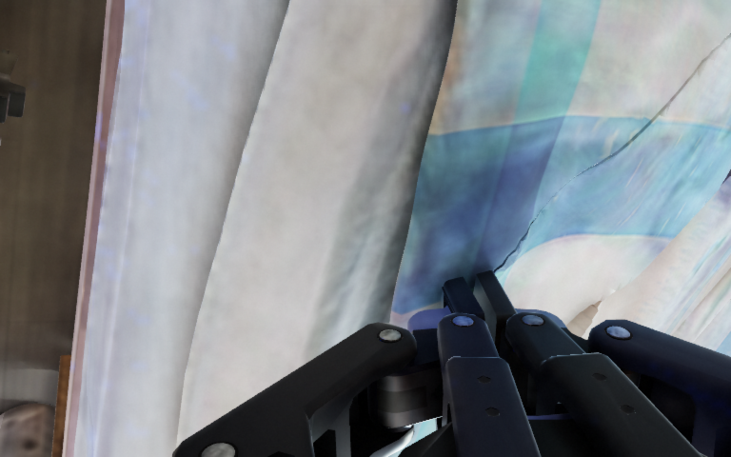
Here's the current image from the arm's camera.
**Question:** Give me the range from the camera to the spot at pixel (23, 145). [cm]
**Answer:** The depth is 112.0 cm.

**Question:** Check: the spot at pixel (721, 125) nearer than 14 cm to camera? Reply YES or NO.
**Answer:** NO.

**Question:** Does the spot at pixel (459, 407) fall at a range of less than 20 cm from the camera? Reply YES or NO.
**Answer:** YES.

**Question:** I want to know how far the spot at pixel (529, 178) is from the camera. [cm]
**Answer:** The camera is 15.4 cm from the spot at pixel (529, 178).

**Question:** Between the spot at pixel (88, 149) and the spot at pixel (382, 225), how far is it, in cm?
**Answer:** 120.6 cm or so.

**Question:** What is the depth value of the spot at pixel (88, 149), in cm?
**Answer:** About 117.8 cm from the camera.

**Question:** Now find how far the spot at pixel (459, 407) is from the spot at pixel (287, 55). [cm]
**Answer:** About 9.9 cm.

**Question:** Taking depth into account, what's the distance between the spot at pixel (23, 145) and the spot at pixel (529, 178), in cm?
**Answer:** Estimated: 124.9 cm.

